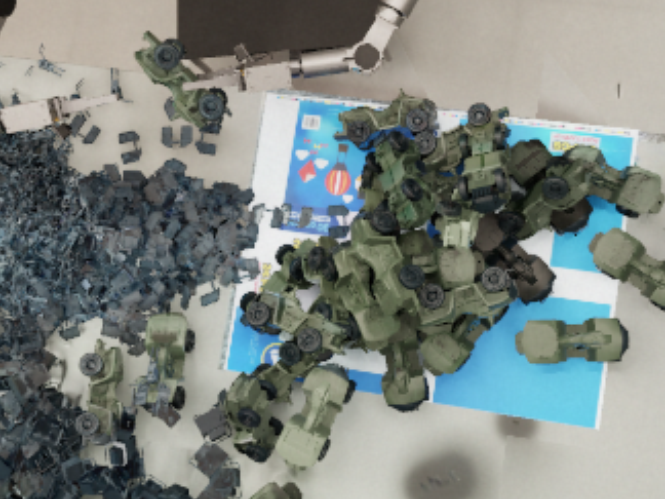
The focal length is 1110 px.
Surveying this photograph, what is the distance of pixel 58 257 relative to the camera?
7.191 ft

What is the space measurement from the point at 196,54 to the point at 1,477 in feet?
3.505

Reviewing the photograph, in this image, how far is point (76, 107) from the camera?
1.950 metres

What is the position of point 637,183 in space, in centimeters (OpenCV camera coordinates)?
(54.5, -11.7, 197.3)

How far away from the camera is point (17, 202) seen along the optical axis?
217.2 cm

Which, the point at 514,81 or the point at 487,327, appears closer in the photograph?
the point at 487,327

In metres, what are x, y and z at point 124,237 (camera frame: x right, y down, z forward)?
(-0.398, -0.024, 2.150)

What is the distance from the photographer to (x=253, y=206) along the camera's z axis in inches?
85.61

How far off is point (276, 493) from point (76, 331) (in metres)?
0.525

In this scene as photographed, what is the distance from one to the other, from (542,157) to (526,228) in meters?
0.136

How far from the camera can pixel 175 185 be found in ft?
7.178

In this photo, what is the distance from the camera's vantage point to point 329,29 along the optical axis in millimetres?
2600

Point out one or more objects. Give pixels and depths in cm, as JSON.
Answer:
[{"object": "green toy truck", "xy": [475, 189], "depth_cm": 189.0}]

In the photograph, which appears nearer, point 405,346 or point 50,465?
point 405,346

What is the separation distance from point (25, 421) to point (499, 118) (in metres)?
1.070

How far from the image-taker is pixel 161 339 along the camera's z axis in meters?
2.120

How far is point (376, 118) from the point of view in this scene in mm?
2106

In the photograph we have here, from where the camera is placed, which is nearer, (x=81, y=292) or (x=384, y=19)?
(x=384, y=19)
